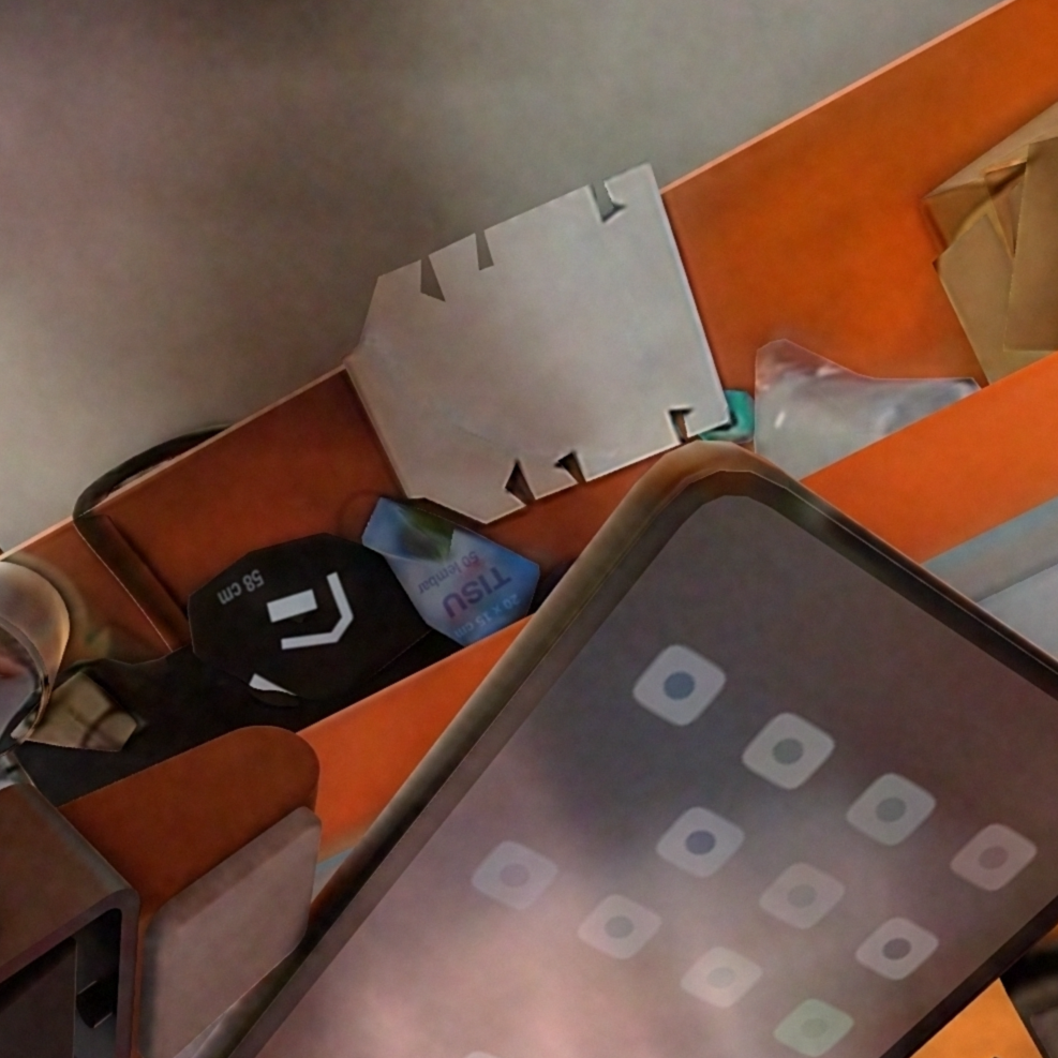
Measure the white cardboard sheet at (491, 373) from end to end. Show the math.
Actual span ≈ 35.4 cm
Endpoints: (373, 424), (690, 290)
Apparent span = √((690 - 373)² + (424 - 290)²) = 344 px
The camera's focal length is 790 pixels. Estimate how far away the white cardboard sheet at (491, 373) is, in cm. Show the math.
Distance = focal length × actual span / apparent span = 790 × 35.4 / 344 = 81.3 cm
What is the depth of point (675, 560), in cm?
8.9
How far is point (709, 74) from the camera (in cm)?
89.4
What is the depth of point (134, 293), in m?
0.93
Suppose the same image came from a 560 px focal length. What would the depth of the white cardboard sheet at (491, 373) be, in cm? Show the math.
Distance = focal length × actual span / apparent span = 560 × 35.4 / 344 = 57.6 cm
